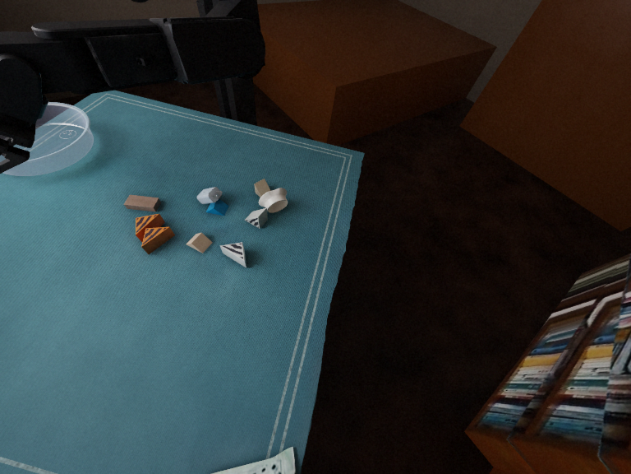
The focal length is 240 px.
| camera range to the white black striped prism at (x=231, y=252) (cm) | 44.6 |
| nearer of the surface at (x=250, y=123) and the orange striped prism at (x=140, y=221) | orange striped prism at (x=140, y=221) |
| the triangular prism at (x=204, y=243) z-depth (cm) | 47.2 |
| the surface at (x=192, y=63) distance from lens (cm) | 40.5 |
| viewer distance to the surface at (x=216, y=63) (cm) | 42.8 |
